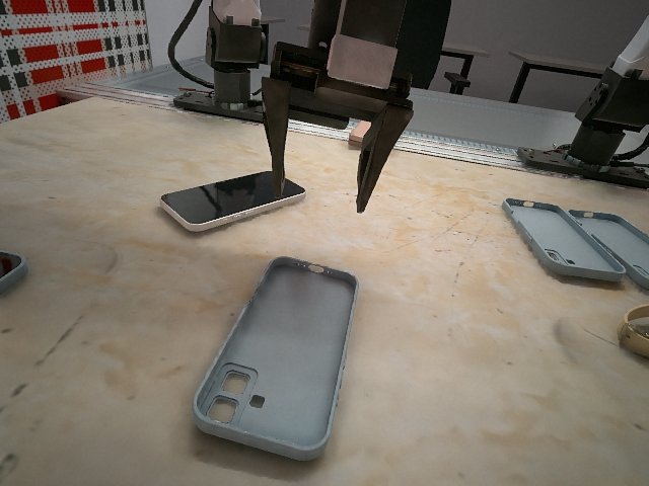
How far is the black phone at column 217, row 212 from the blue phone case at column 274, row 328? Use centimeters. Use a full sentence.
Taking depth into account, the black phone at column 217, row 212 and the blue phone case at column 274, row 328 are 15.6 centimetres apart.
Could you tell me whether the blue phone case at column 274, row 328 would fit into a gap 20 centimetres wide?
Yes
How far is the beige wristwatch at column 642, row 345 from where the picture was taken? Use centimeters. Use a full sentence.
Seen from the camera, the beige wristwatch at column 642, row 345 lies at a depth of 27.2 centimetres.
